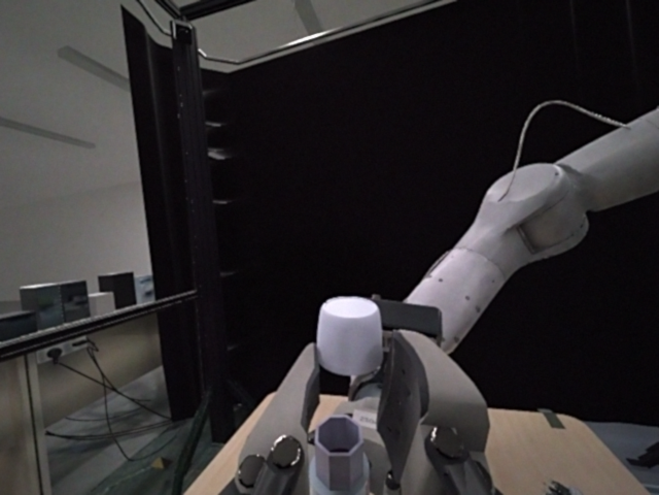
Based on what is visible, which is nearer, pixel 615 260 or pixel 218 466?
pixel 218 466

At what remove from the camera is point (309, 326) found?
5.326ft

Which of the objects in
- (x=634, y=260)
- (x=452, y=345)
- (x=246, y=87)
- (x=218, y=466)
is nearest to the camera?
(x=452, y=345)

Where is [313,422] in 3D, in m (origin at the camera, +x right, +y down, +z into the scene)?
(-0.031, 0.337, 0.510)

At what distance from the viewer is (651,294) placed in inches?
45.88

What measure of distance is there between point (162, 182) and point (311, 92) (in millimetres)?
965

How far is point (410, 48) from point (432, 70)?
17.3cm

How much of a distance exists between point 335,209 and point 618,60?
143.0 cm

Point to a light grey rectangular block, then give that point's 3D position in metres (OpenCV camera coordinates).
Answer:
(96, 305), at (-1.166, 0.291, 1.321)

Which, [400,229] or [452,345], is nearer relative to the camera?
[452,345]

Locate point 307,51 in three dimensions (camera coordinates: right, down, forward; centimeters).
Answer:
(-13.0, -115.4, 155.5)

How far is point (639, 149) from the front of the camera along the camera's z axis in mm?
308

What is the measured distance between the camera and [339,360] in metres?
0.104

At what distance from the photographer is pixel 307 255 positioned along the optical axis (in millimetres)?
1608

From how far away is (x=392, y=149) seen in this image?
56.84 inches

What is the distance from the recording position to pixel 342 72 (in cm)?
150.3

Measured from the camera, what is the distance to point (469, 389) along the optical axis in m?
0.077

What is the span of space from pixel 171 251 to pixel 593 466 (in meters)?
1.525
